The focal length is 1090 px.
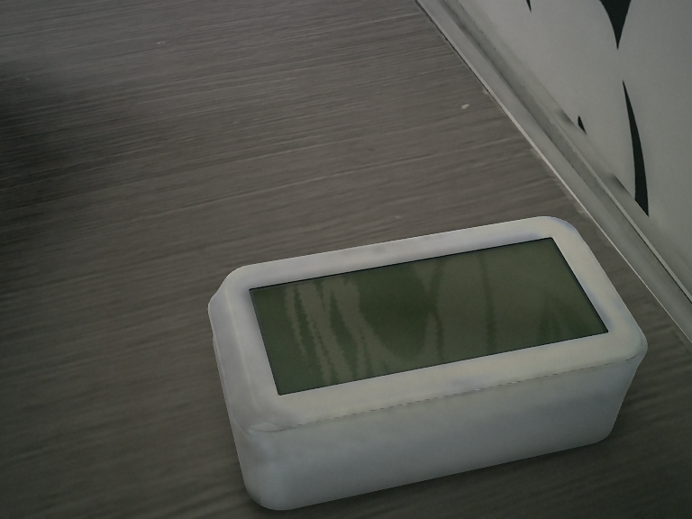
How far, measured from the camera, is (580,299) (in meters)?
0.367

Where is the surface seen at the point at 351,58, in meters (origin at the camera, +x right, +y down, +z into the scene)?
(0.003, -0.104, 0.561)

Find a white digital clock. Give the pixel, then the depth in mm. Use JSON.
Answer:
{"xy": [323, 419], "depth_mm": 327}

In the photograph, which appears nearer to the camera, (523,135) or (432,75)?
(523,135)

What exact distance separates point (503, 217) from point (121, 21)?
0.251 metres

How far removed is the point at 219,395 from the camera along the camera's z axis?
1.288ft

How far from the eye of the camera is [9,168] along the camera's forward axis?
1.610ft

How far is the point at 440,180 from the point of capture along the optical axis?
0.485 meters

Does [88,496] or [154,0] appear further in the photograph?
[154,0]

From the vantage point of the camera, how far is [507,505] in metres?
0.358

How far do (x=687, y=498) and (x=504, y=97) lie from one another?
0.257m

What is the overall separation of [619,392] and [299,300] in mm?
109

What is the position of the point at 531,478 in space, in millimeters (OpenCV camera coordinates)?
(62, 73, 366)

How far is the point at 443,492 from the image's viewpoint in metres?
0.362

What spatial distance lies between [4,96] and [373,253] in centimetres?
24.7

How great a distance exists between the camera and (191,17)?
592 mm

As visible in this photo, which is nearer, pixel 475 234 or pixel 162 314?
pixel 475 234

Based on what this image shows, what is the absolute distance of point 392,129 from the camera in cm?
51.4
